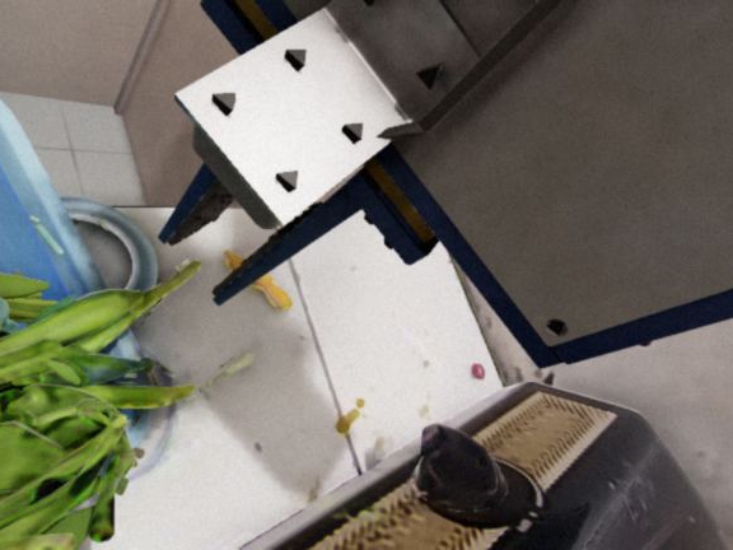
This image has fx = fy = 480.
Report the point-to-point distance between the green water spinach sprig at (79,317) and the orange elongated scrap at (269,285). Measure in cm. Leave out the unit.
=> 11.7
The orange elongated scrap at (269,285) — depth? Measure in cm. Leave out the unit.
=> 29.0
What distance is pixel (447,163) from the camera at? Measure in cm. Leave out the unit.
=> 9.7
